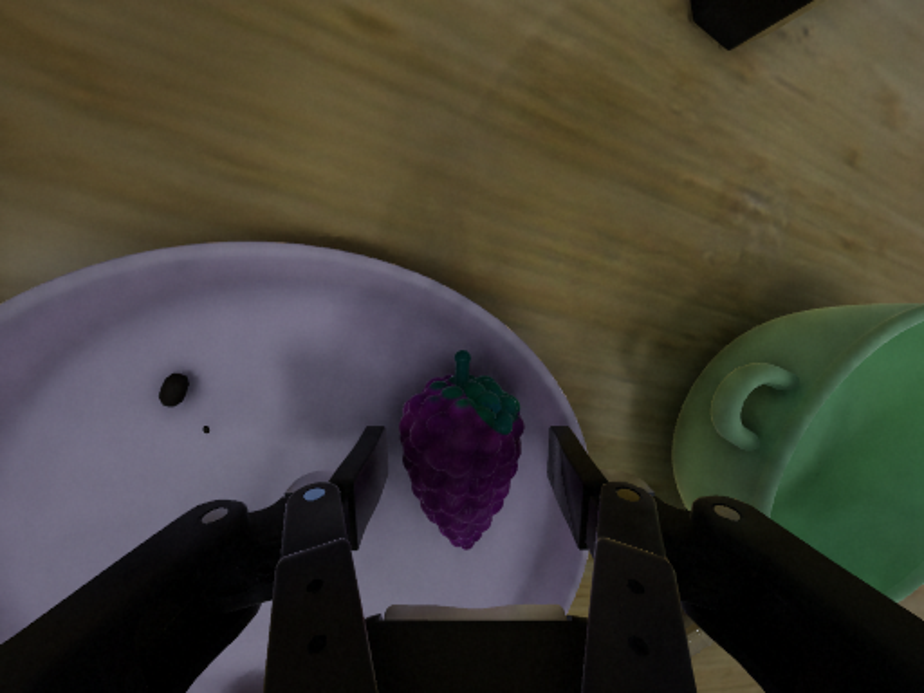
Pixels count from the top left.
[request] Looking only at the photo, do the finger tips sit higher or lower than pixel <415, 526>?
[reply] higher
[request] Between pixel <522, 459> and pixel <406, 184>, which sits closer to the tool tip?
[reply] pixel <522, 459>
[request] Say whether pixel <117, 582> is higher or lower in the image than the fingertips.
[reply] lower
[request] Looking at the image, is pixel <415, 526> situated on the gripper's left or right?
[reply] left
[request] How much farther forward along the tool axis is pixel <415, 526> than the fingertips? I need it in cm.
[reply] 1.2 cm
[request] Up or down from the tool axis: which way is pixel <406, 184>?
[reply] up
